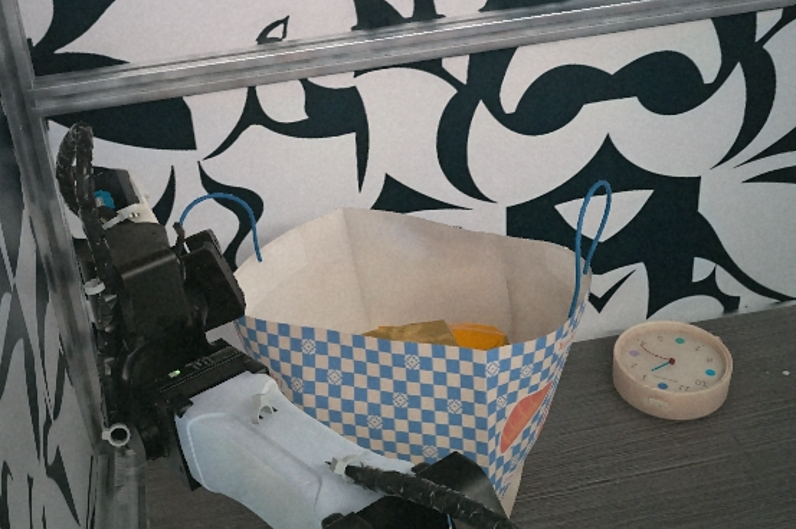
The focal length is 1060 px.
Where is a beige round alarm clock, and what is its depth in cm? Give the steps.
Location: (688, 383)
Edge pixels: (613, 370), (732, 370)
Size in pixels = 732 - 613 = 119 px
Real size ≈ 12.2 cm
Distance = focal length · real size / size in pixels = 1060 · 12.2 / 119 = 108.7 cm
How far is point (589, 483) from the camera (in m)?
1.060
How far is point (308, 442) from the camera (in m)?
0.559
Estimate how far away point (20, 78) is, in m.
0.976
